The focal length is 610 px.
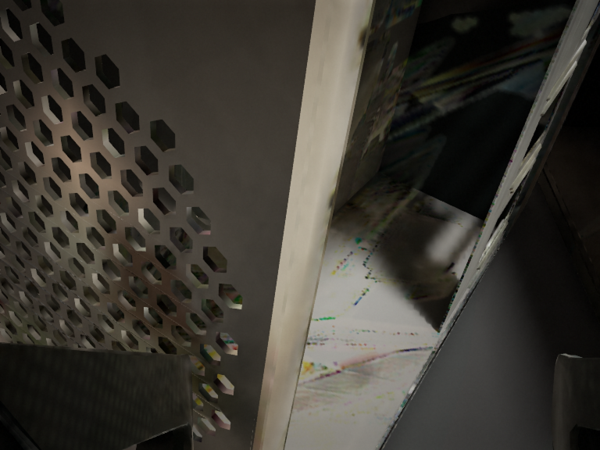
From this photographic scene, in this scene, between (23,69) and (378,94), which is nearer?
(23,69)

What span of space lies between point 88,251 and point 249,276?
0.774 ft

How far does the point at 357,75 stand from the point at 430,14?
1.208 ft

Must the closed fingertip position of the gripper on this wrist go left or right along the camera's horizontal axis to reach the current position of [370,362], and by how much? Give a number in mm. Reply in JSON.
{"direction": "right", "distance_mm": 28}

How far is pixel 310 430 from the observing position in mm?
292

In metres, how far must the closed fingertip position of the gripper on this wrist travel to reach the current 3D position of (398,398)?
0.237

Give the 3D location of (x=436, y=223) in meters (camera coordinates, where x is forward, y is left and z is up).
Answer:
(0.434, -0.098, 0.001)

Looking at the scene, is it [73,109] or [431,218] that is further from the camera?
[431,218]

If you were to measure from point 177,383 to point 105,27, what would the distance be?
4.3cm

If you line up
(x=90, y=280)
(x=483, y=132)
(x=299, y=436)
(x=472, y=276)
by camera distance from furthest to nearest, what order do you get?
(x=483, y=132) > (x=472, y=276) > (x=299, y=436) > (x=90, y=280)

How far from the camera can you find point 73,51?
0.183 meters

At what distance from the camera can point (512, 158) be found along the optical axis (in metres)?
0.272

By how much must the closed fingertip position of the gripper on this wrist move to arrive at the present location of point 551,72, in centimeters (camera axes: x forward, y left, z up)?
(16.1, -9.3, 8.8)

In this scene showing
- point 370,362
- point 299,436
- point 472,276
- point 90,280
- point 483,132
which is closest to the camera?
point 90,280

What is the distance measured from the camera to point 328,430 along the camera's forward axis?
11.57 inches

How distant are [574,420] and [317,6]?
0.063 metres

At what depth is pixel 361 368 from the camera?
325 mm

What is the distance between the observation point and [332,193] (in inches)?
2.74

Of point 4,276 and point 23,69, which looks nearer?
point 23,69

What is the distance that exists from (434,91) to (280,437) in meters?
0.359

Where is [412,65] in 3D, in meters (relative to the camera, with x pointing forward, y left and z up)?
(0.421, -0.078, 0.111)

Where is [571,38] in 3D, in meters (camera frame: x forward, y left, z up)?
(0.260, -0.117, 0.080)

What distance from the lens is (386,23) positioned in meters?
0.355

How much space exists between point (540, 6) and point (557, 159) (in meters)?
0.161

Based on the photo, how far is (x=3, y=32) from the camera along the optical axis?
0.075 metres

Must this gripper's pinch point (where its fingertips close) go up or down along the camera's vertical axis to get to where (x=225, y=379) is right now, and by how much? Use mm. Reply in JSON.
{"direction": "down", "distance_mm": 53}

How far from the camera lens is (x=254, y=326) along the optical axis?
76 mm
